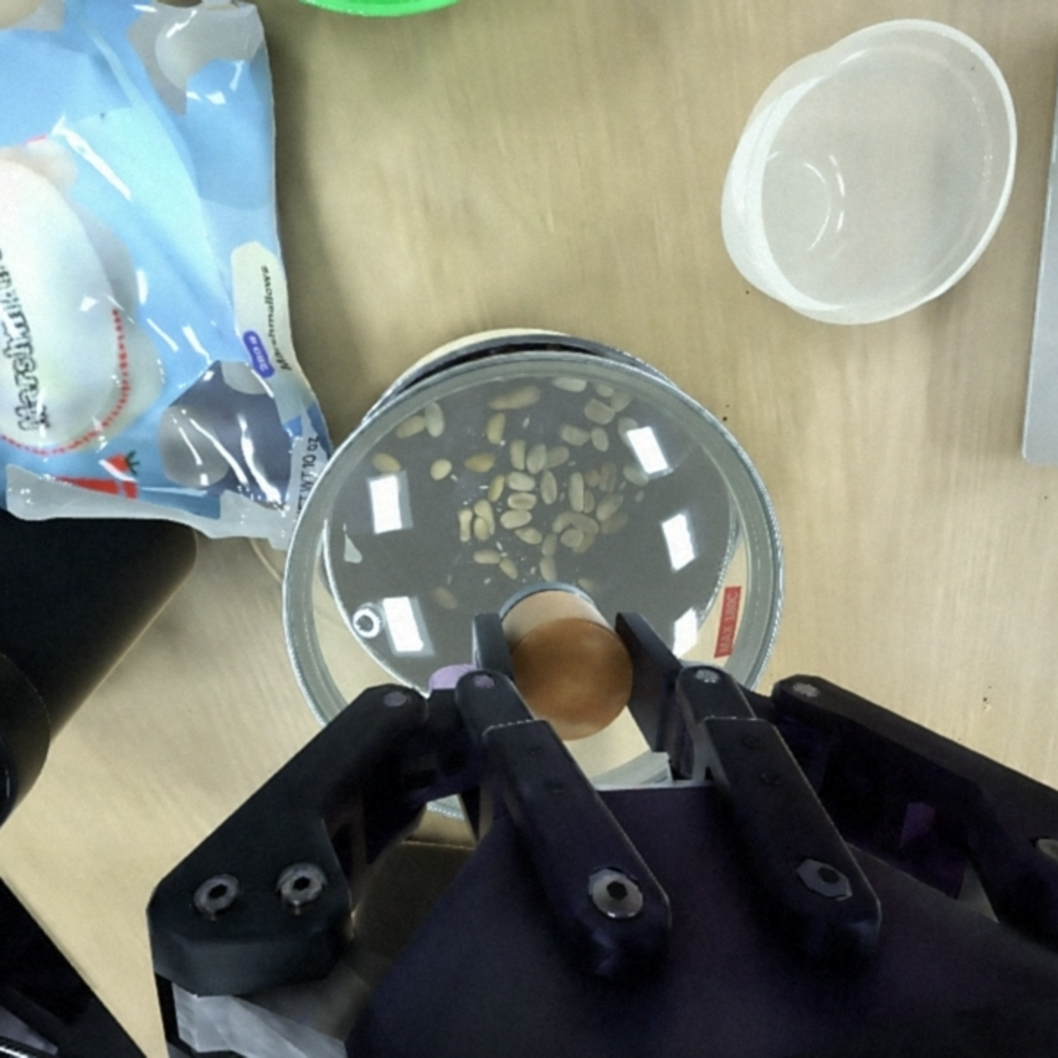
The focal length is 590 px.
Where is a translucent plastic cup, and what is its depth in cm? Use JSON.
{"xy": [886, 144], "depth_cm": 23.6}
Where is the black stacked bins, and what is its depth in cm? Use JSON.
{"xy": [22, 609], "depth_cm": 18.1}
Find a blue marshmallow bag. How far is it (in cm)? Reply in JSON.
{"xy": [0, 247], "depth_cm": 18.9}
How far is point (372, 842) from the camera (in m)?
0.108
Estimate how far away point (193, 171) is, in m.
0.202
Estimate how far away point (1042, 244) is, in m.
0.268
